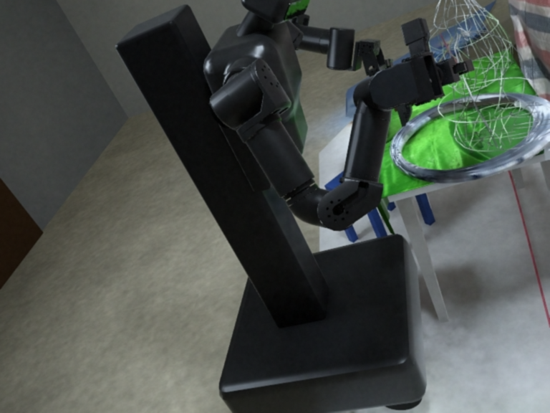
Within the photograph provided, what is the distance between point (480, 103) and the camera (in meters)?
1.745

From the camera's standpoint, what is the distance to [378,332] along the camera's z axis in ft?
5.271

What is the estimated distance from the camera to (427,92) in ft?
3.855

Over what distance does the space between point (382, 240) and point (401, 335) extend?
0.436 m

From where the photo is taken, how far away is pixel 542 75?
2.411 m

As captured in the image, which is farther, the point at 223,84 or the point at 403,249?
the point at 403,249

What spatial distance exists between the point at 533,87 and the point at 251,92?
186.4 cm

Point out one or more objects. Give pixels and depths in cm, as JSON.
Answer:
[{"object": "blue stool", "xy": [420, 201], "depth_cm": 225.0}]

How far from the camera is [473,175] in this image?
1466 millimetres

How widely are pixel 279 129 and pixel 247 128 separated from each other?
0.065 m

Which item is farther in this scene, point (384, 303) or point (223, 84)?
point (384, 303)

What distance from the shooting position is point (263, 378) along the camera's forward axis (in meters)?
1.647

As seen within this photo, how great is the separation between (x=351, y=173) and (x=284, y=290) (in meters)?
0.635

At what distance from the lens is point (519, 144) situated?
148.0cm

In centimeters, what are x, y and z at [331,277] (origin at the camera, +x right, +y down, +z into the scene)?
(18.5, 23.2, 188.7)

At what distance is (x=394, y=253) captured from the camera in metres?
1.851

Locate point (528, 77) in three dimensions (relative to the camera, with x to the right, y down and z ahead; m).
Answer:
(1.126, -0.575, 2.548)
